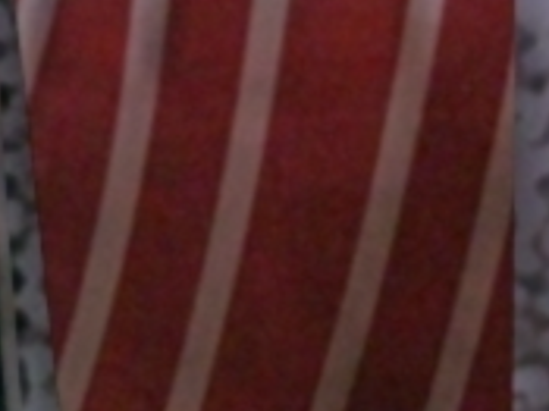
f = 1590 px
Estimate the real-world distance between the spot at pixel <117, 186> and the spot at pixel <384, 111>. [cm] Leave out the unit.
1.4
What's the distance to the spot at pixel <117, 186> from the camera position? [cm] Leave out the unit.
8.2
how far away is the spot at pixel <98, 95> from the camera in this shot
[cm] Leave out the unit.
8.1
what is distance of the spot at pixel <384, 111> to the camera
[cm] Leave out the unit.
8.2
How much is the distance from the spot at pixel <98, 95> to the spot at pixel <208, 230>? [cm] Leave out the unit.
0.9
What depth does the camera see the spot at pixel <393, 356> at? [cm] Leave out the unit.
8.7
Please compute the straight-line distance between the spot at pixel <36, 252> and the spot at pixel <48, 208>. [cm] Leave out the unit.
1.4
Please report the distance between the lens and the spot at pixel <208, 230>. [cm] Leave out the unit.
8.4
